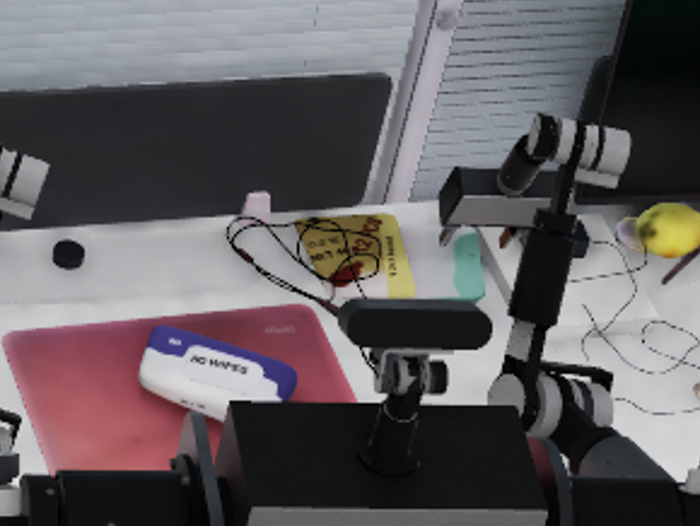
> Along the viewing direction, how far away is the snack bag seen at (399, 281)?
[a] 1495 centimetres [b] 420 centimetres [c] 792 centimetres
b
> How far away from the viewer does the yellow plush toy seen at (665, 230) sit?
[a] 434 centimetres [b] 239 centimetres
a
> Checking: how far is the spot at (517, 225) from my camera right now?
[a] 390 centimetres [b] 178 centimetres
a
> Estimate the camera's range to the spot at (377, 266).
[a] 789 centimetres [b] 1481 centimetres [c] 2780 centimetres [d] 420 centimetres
d
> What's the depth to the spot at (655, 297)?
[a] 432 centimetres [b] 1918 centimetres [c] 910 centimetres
a
